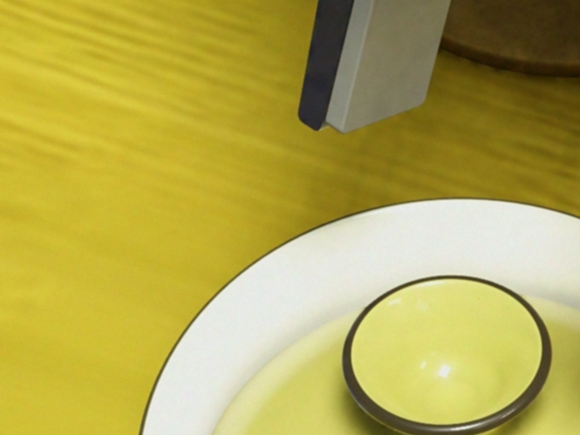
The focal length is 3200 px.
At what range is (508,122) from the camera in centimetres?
56.1

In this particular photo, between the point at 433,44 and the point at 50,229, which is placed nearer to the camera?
the point at 433,44

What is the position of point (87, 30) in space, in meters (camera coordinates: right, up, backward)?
(-0.037, 0.034, -0.580)

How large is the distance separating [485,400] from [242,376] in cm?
4.8

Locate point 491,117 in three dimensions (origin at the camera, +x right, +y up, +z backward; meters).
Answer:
(0.035, 0.018, -0.562)

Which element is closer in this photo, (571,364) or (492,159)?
(571,364)

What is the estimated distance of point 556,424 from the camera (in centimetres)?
44.0

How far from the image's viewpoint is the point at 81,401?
0.534 m

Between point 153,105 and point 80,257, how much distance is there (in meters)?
0.034

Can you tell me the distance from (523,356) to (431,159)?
12.9 cm

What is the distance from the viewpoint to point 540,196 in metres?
0.552

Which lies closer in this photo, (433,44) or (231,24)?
(433,44)

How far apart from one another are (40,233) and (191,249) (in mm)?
27

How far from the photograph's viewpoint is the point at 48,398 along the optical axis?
21.06 inches

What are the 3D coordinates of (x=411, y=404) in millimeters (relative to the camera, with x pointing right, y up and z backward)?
(17, -26, -437)

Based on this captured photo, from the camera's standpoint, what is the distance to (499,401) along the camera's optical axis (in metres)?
0.431

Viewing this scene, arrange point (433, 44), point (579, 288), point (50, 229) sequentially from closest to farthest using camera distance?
point (433, 44)
point (579, 288)
point (50, 229)

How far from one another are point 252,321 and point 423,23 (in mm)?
64

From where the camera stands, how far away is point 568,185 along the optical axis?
552mm

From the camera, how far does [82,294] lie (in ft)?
1.793

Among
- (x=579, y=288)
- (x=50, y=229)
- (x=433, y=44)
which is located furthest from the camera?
(x=50, y=229)

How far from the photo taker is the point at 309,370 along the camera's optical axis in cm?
45.6

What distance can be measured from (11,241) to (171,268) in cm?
2.9
